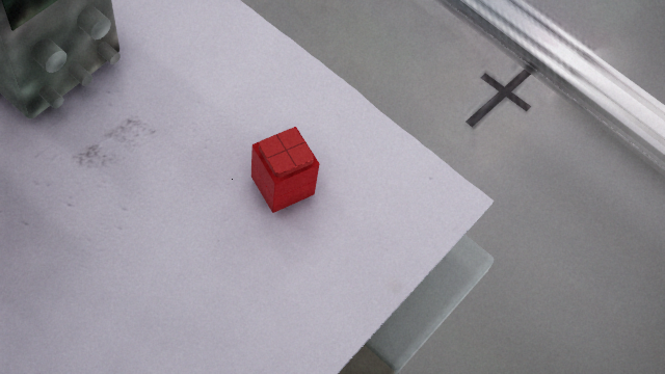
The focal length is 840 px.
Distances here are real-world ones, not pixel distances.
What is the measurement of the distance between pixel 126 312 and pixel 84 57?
0.176 meters

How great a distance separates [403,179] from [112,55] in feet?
0.691

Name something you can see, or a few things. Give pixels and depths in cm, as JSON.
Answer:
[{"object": "red toy brick", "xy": [289, 151], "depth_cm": 51.0}]

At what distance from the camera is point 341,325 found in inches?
19.82

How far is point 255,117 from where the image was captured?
22.51 inches

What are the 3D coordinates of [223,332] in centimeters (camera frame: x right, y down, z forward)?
(-6.4, 8.6, 49.4)

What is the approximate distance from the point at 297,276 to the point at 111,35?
0.685 ft

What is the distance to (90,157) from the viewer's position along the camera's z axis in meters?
0.544

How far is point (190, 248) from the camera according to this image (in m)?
0.519

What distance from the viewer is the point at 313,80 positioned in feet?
1.944

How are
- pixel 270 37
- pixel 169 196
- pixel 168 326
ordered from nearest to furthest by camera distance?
pixel 168 326, pixel 169 196, pixel 270 37

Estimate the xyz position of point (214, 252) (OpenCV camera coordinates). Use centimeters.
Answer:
(-7.3, 4.1, 51.9)

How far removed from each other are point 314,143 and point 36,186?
0.181 m

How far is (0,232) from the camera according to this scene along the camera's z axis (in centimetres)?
51.1

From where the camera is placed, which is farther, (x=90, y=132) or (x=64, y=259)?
(x=90, y=132)

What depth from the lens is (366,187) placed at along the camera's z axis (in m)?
0.553

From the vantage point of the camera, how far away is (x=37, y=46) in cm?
50.6

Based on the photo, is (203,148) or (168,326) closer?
(168,326)
